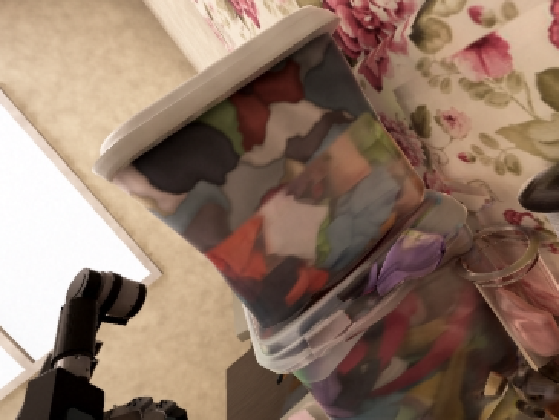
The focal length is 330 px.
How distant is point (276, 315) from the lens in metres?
0.388

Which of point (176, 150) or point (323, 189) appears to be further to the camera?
point (323, 189)

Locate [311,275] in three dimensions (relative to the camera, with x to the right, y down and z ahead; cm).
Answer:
(3.9, 7.3, 38.3)

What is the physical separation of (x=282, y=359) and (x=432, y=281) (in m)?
0.194

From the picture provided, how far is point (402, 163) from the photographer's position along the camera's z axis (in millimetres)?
389

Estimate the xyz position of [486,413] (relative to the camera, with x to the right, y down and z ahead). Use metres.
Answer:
(0.264, 0.256, 0.415)

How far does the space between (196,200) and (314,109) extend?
0.158m

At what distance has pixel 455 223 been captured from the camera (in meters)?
0.360

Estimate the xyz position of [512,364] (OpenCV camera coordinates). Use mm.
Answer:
(307, 202, 421)

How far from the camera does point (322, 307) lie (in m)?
0.359

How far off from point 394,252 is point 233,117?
8.55 inches

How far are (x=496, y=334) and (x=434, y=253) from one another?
0.657 feet

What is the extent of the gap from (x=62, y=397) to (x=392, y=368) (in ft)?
1.286

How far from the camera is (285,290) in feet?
1.245

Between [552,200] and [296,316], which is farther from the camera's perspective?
[296,316]

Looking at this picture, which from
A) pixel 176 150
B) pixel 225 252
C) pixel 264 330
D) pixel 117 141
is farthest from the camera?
pixel 264 330

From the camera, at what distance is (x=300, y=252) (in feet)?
1.235

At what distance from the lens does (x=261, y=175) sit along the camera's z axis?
0.354 metres

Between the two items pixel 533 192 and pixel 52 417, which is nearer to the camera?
pixel 533 192

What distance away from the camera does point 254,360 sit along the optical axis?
1105 mm

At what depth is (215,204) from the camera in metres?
0.350

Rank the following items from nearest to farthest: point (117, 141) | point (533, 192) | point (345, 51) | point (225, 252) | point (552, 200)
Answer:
point (552, 200), point (533, 192), point (117, 141), point (225, 252), point (345, 51)

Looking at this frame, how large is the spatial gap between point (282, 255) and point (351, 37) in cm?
30.8
